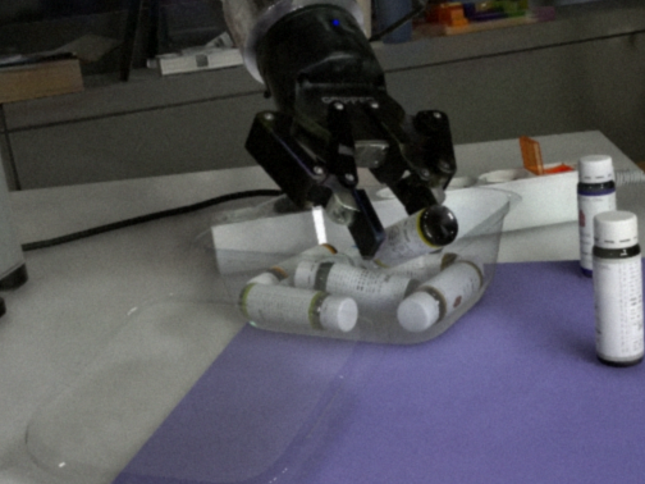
What's the distance to the black power cord @ (109,228) from the camera position? Give it in inches.
Answer:
35.0 inches
What's the distance to the white bottle @ (622,314) from the camera position? Give it in inches.
Answer:
18.0 inches
What's the distance to the spot at (353,49) from the camera position? Give it in inches.
Answer:
22.6 inches
What's the distance to the spot at (136,217) from the camera position? Give it in inches.
Answer:
37.0 inches
What's the distance to the spot at (620,460) from the camera position? Give it in inches.
Answer:
15.2 inches
What's the distance to the spot at (561,282) from the camera position? Give it in inches.
Answer:
23.5 inches
What's the range from the camera to the spot at (286,35)? Give it in inches.
Answer:
23.1 inches
I need to know which of the spot at (444,466) and the spot at (320,18) is farther from the camera.
Answer:
the spot at (320,18)
